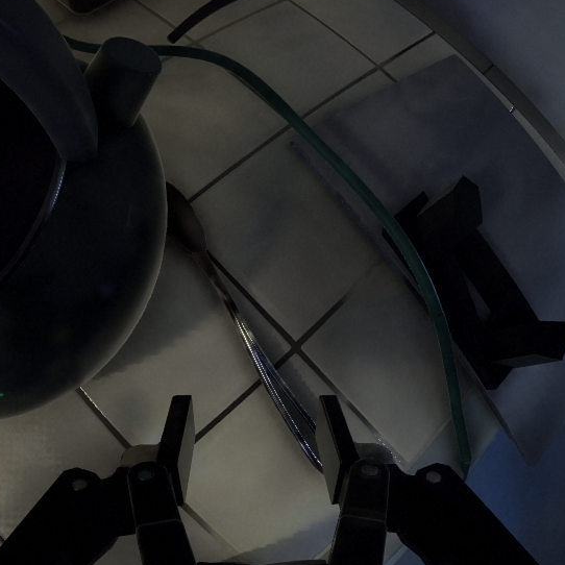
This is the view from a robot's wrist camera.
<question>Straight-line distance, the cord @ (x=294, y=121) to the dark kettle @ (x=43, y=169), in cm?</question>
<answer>16.5 centimetres.</answer>
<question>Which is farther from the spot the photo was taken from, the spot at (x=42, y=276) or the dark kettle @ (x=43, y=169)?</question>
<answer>The dark kettle @ (x=43, y=169).</answer>
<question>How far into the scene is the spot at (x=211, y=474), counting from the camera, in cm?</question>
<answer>20.8 centimetres.</answer>
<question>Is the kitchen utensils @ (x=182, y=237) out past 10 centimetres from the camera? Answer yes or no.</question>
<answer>Yes.</answer>
